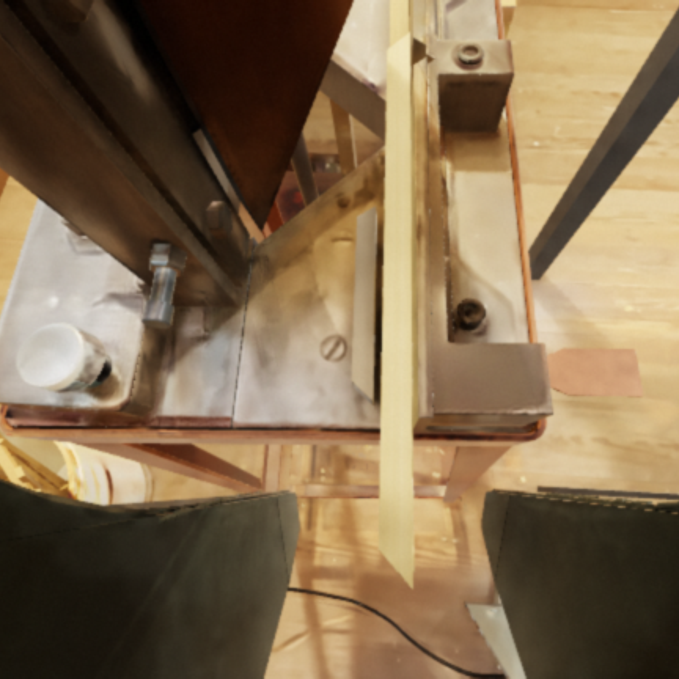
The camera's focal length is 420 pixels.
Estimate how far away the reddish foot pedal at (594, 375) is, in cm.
73.5
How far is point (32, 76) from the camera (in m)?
0.084
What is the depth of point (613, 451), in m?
1.087
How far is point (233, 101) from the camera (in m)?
0.144
